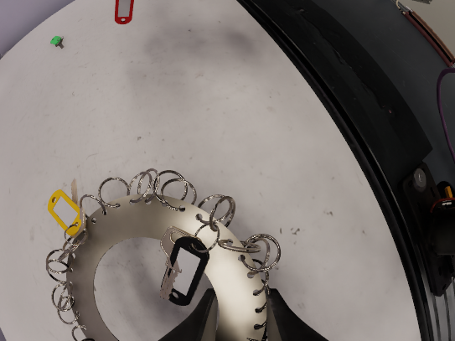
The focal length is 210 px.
<question>I need to point straight at the key at (x=126, y=13). How much left/right, how much up/down?</question>
<answer>13.3 centimeters left, then 26.2 centimeters up</answer>
<question>Check: the spot at (x=406, y=323) lies to the left of the end effector? Yes or no?</question>
<answer>no</answer>
<question>Tell me the sideways offset of the spot at (x=122, y=260) relative to the end effector.</question>
<answer>12.9 centimeters left</answer>
<question>Along the approach axis only, how far from the fingertips to the key at (x=126, y=13)?</question>
<answer>~4.5 centimeters</answer>
<question>How far laterally do the gripper fingers have to travel to be aligned with the spot at (x=384, y=54)?</question>
<answer>26.0 centimeters right</answer>
<question>Along the gripper's pointing direction, how far is the fingertip plane from the spot at (x=122, y=260)?</question>
<answer>~7.4 centimeters</answer>
